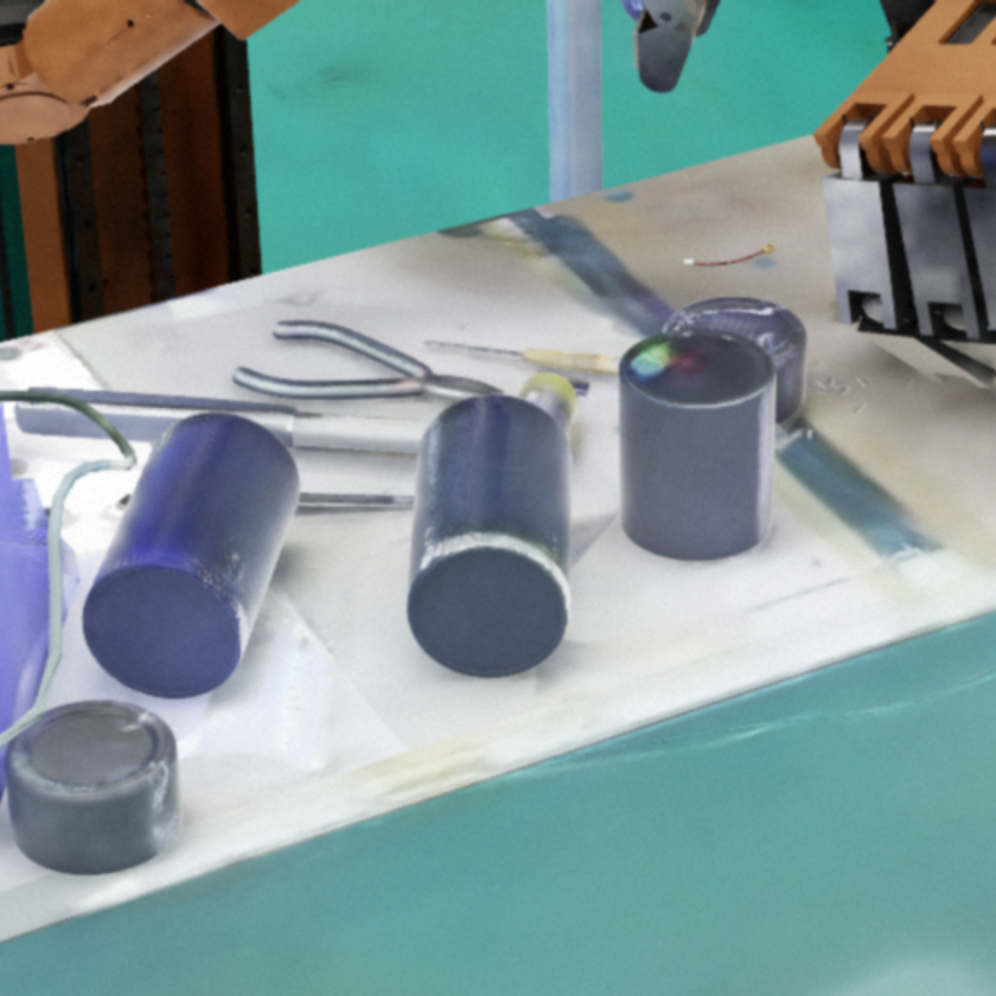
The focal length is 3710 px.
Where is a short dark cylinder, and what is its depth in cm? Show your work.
Location: (102, 822)
Edge pixels: (7, 795), (179, 779)
Size in pixels = sqrt((179 - 7)^2 + (795 - 779)^2) = 173 px
True size ≈ 6.3 cm
Depth = focal length * true size / size in pixels = 3710 * 6.3 / 173 = 135.1 cm
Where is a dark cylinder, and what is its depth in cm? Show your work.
Location: (493, 505)
Edge pixels: (411, 534), (570, 537)
Size in pixels = sqrt((570 - 411)^2 + (537 - 534)^2) = 159 px
True size ≈ 6.3 cm
Depth = focal length * true size / size in pixels = 3710 * 6.3 / 159 = 147.0 cm
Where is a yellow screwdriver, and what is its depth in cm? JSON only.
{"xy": [538, 358], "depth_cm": 167.1}
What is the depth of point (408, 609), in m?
1.449
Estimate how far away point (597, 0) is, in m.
2.752
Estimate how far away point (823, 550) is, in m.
1.547
